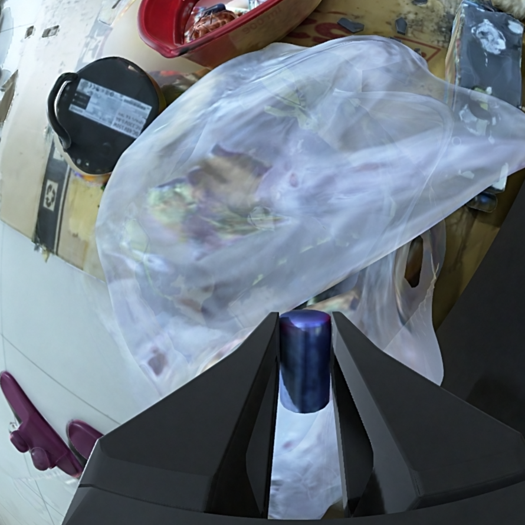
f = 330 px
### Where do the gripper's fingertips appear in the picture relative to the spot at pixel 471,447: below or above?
In the picture, the gripper's fingertips are above the spot at pixel 471,447.

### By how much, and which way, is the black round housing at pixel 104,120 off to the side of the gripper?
Taken left-right from the claw, the black round housing at pixel 104,120 is located 7.9 inches to the left.

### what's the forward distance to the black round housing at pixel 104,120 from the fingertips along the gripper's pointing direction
The gripper's remaining advance to be level with the black round housing at pixel 104,120 is 8.7 inches.

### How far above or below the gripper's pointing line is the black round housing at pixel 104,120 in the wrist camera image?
The up/down offset of the black round housing at pixel 104,120 from the tool axis, in the gripper frame, is 2.5 inches up.

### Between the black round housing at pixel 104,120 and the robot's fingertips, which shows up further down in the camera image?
The robot's fingertips are further down in the camera image.

